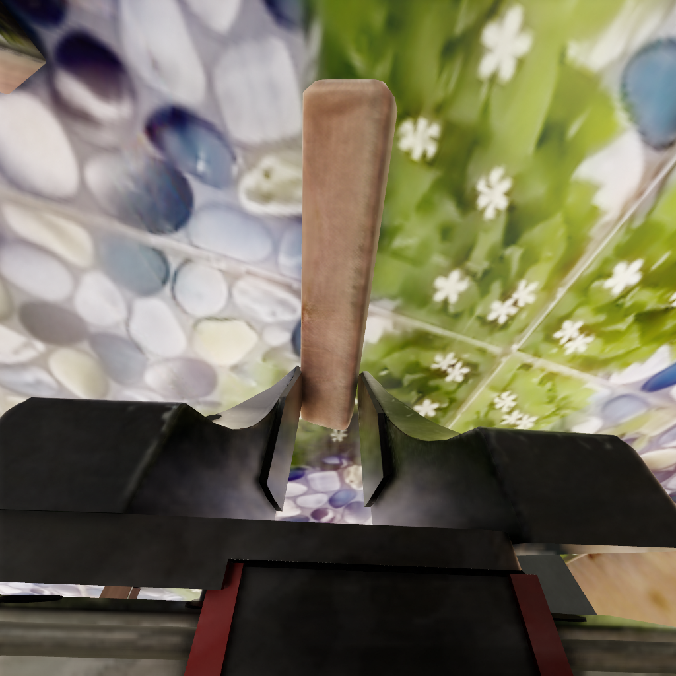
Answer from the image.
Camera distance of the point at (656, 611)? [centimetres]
34 cm
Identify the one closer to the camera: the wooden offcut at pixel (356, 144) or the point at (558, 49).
the wooden offcut at pixel (356, 144)
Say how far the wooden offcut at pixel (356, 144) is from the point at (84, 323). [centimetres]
22 cm
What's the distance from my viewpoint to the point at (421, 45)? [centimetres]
12 cm
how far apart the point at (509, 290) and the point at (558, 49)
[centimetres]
12 cm
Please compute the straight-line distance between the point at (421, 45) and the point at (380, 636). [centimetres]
19 cm
